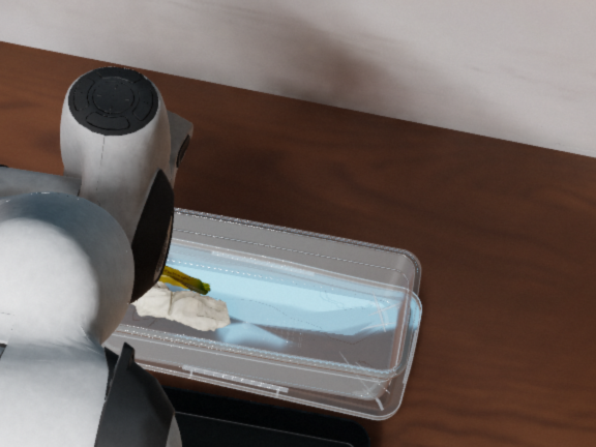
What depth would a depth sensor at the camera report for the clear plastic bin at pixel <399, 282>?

1.77m or so.

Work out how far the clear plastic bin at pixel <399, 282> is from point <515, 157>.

Close to 0.23m.

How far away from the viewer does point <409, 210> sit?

Estimated at 1.87m.

